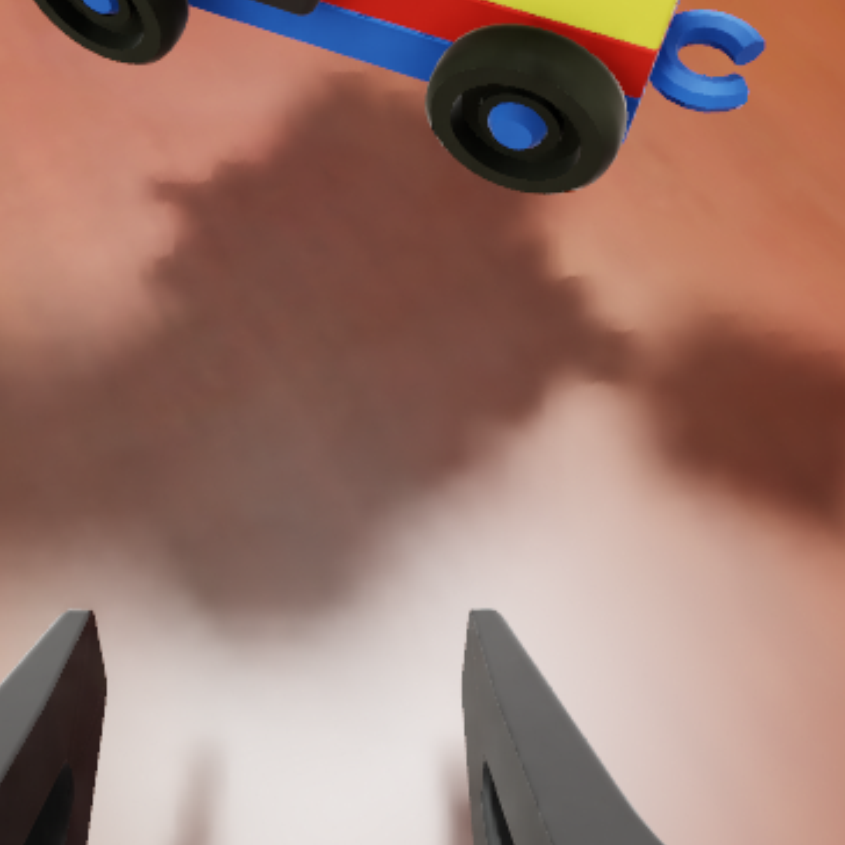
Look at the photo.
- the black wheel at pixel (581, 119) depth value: 127 mm.
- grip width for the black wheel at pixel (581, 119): 27 mm.
